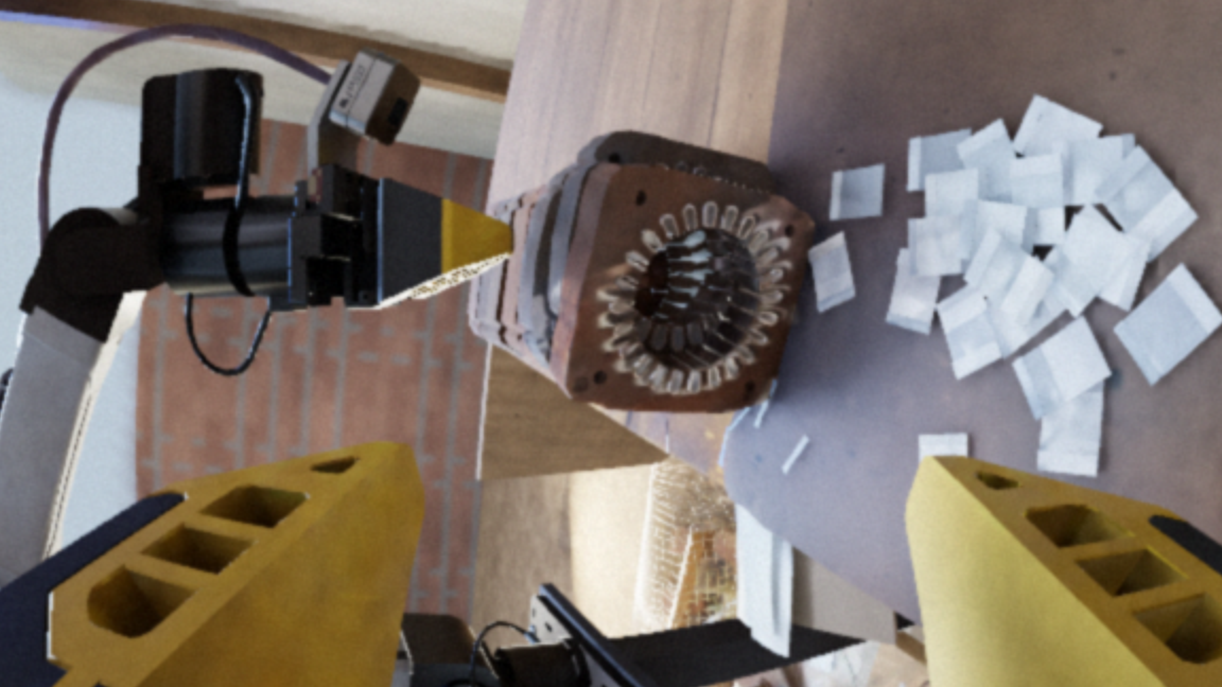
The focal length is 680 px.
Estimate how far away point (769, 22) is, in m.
0.415
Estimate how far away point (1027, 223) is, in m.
0.239
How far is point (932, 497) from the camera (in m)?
0.089
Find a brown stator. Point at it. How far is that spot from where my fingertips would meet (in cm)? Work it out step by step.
Where the fingertips would meet: at (661, 482), depth ≈ 9.6 cm
Brown stator: at (614, 208), depth ≈ 29.3 cm
Forward = object depth − fingertip depth = 29.3 − 9.6 = 19.7 cm
Right of the fingertips ≈ -2.5 cm
Down from the fingertips ≈ -6.6 cm
Straight-line distance = √(forward² + right² + down²) = √(19.7² + (-2.5)² + (-6.6)²) = 20.9 cm
